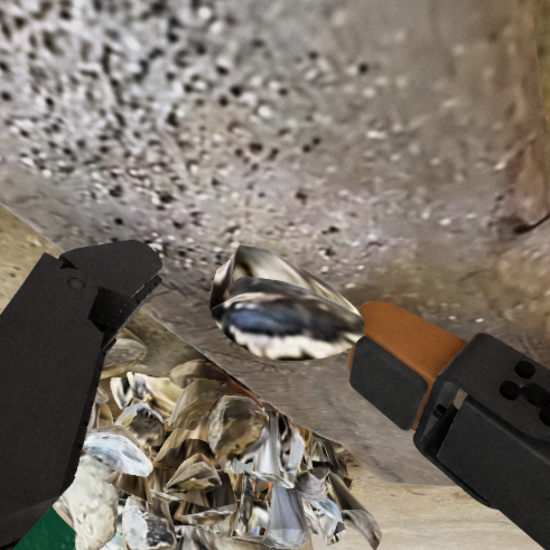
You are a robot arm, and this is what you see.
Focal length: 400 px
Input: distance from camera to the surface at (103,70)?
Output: About 83 millimeters
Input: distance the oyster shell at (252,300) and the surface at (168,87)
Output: About 64 millimeters
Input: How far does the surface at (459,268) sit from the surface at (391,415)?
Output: About 47 millimeters
